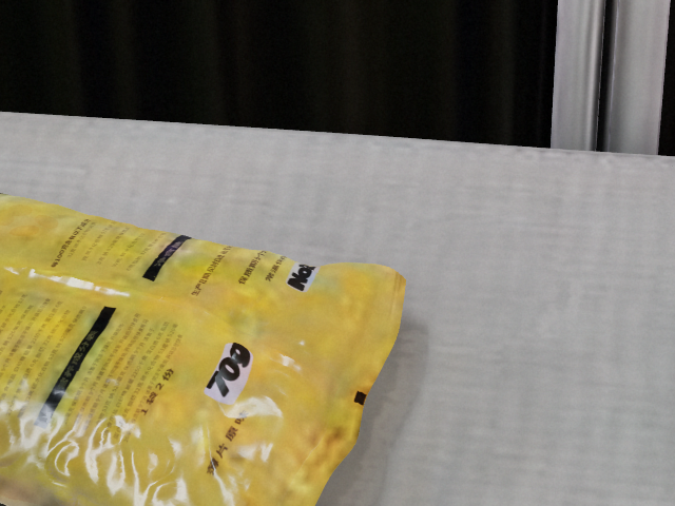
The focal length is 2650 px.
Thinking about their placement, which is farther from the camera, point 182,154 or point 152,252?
point 182,154

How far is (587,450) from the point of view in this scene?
1.001 meters

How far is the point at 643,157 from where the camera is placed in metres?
1.156

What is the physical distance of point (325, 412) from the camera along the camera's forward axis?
0.979 m

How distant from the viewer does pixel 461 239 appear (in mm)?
1108

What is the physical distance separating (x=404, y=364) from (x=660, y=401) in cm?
10.1

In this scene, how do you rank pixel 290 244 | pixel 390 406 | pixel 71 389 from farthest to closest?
pixel 290 244, pixel 390 406, pixel 71 389

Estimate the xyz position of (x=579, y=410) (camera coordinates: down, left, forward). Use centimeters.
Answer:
(6.1, -9.3, 102.0)

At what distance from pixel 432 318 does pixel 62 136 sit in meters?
0.207

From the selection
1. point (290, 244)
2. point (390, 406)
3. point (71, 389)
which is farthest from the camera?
point (290, 244)

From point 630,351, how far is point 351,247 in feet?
0.426

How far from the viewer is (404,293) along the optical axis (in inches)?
40.86

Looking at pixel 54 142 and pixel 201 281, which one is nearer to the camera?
pixel 201 281

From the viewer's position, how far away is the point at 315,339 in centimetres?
99.9

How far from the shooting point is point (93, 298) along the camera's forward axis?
99.5 centimetres

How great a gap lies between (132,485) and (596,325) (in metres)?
0.225

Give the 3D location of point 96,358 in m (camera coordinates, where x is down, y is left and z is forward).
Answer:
(0.039, 0.088, 0.968)

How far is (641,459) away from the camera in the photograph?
39.25 inches

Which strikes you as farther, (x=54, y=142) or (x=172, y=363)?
(x=54, y=142)

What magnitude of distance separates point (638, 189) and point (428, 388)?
162 mm

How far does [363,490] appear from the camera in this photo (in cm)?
98.4

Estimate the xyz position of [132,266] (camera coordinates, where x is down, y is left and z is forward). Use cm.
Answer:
(0.5, 7.8, 101.3)

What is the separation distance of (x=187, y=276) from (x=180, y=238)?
0.038 m
